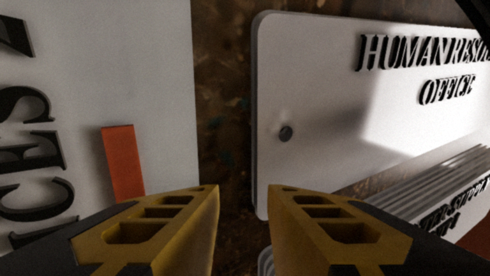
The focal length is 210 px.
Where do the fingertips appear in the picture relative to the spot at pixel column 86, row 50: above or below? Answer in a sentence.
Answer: The fingertips appear below the spot at pixel column 86, row 50 in the picture.
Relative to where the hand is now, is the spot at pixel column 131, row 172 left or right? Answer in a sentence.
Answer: The spot at pixel column 131, row 172 lies to the gripper's left.
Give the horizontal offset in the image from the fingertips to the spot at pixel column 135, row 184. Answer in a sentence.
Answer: The off-center distance of the spot at pixel column 135, row 184 from the gripper centerline is 2.0 inches to the left.
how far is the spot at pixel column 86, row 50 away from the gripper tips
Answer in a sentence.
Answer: The gap between the jaw tips and the spot at pixel column 86, row 50 is about 3.4 inches.
